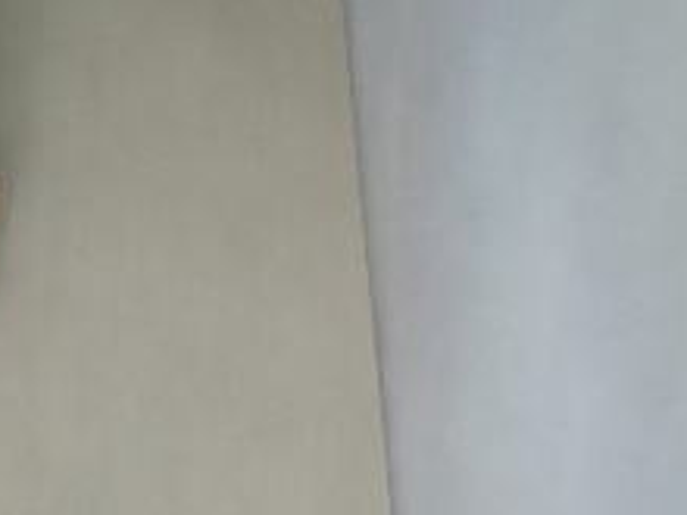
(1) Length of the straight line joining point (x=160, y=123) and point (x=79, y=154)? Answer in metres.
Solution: 0.07
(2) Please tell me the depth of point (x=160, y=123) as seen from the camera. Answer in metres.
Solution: 1.60
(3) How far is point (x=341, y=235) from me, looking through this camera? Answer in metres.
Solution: 1.55
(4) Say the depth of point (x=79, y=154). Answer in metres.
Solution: 1.57
